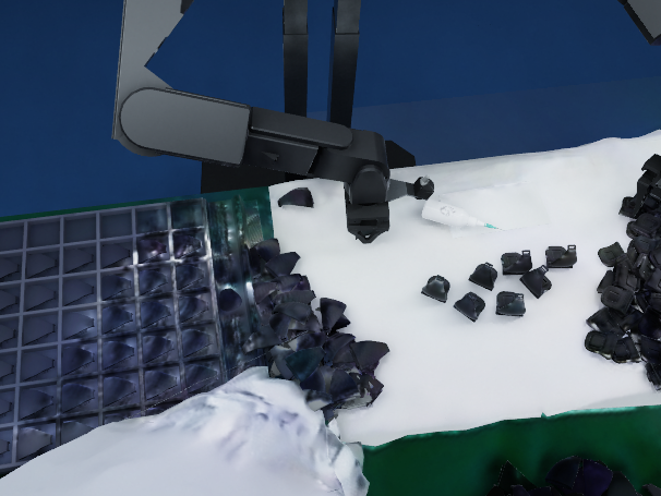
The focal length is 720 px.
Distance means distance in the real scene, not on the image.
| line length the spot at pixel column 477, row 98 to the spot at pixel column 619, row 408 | 1.63 m |
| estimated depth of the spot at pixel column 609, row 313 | 1.15 m |
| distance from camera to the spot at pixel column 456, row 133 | 2.43 m |
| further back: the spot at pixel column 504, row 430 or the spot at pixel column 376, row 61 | the spot at pixel column 376, row 61 |
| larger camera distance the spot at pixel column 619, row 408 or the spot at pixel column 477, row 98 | the spot at pixel column 477, row 98 |
